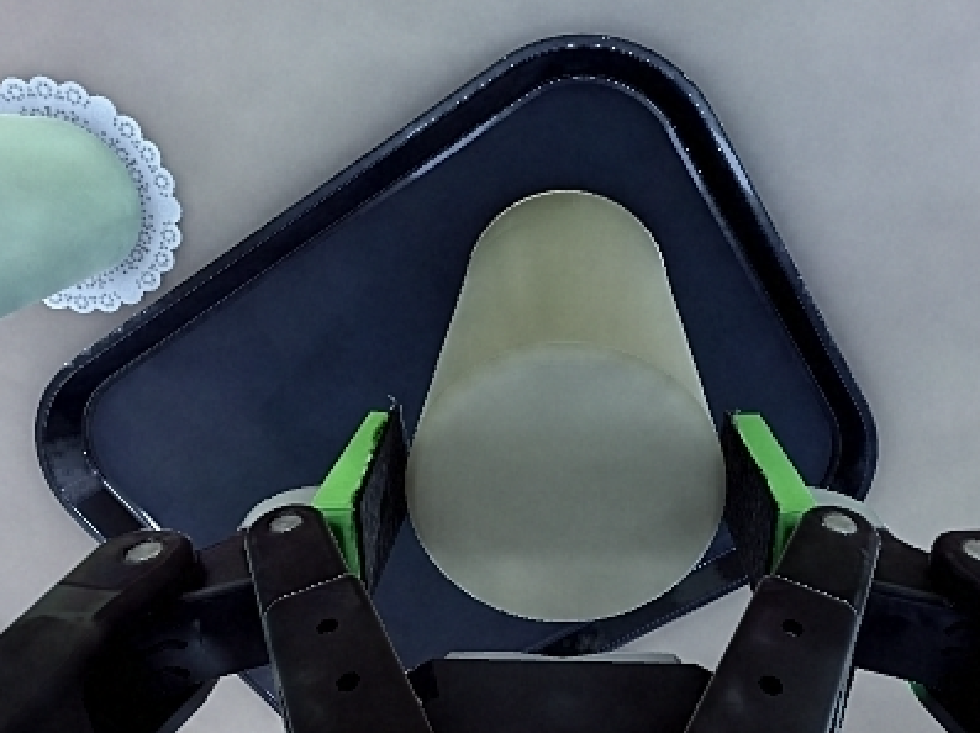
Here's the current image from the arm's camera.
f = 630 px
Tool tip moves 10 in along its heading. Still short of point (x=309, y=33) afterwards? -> Nope.
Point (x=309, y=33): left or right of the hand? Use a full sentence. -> In this image, point (x=309, y=33) sits on the gripper's left.
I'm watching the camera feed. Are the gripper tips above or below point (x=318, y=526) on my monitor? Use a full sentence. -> In the picture, the gripper tips are above point (x=318, y=526).
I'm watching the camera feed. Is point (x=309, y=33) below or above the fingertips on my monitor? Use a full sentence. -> In the photo, point (x=309, y=33) is above the fingertips.
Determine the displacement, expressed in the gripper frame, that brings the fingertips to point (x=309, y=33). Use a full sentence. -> The TCP reaches point (x=309, y=33) after a tool-frame translation of 4.0 in left, 4.2 in up and 5.4 in forward.
